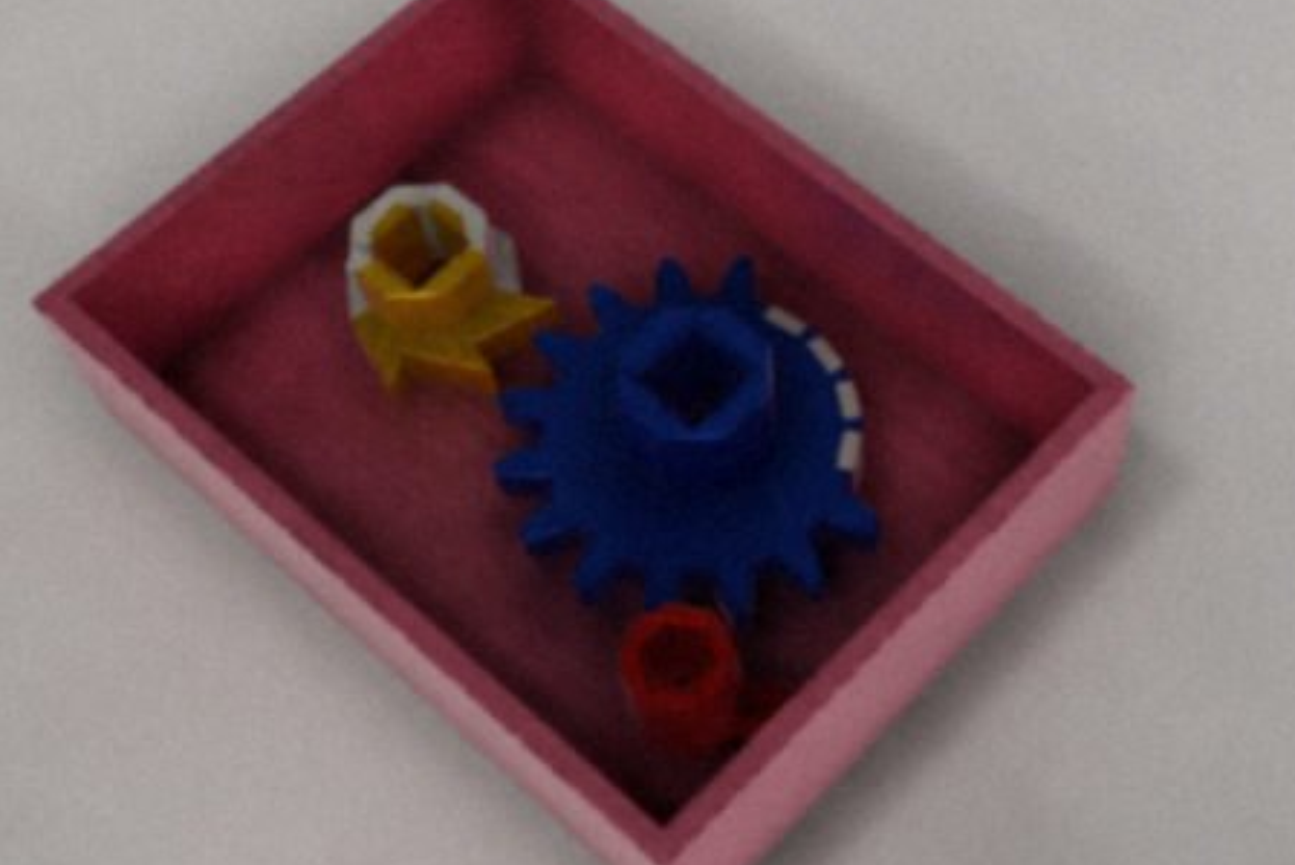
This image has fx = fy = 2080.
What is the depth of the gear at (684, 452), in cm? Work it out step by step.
Actual span ≈ 4.0 cm
Opposite edges: (534, 510), (853, 387)
Apparent span = sqrt((853 - 534)^2 + (510 - 387)^2) = 342 px
Depth = focal length * actual span / apparent span = 2080 * 4.0 / 342 = 24.3 cm
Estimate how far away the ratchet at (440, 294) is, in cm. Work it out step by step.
Actual span ≈ 2.2 cm
Opposite edges: (364, 347), (514, 243)
Apparent span = sqrt((514 - 364)^2 + (347 - 243)^2) = 183 px
Depth = focal length * actual span / apparent span = 2080 * 2.2 / 183 = 25.0 cm
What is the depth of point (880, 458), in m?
0.248
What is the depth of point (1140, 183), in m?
0.272
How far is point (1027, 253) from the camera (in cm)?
26.7
